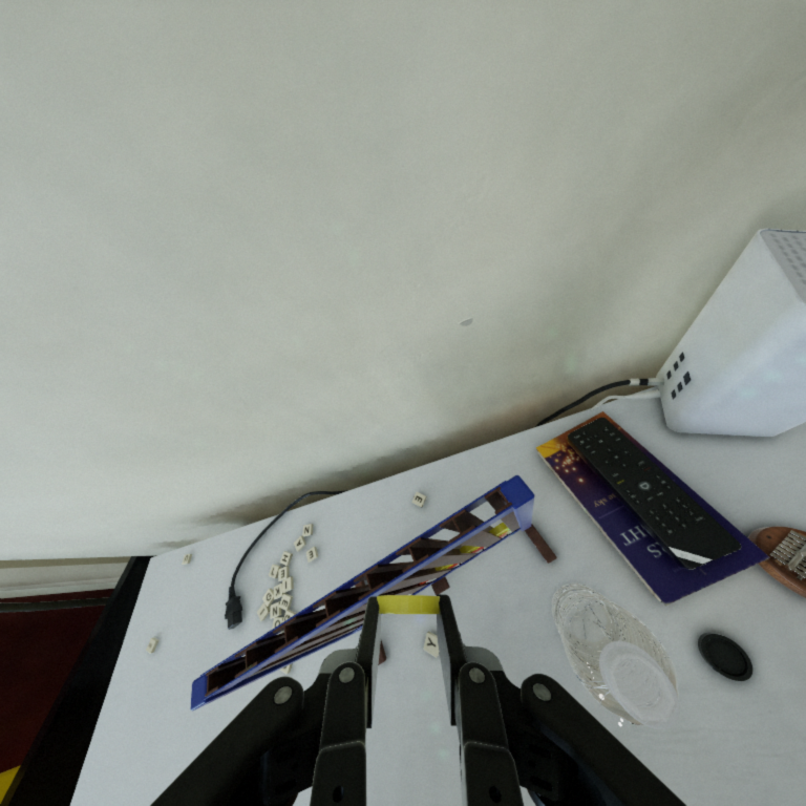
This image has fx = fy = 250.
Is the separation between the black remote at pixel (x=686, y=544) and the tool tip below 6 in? No
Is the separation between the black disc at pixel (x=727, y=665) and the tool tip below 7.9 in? No
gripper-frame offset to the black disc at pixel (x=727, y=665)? Right: 11.7 in / down: 5.1 in / forward: 4.6 in
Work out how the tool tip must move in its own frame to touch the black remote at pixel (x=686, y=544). Right: 10.8 in / down: 0.9 in / forward: 4.8 in
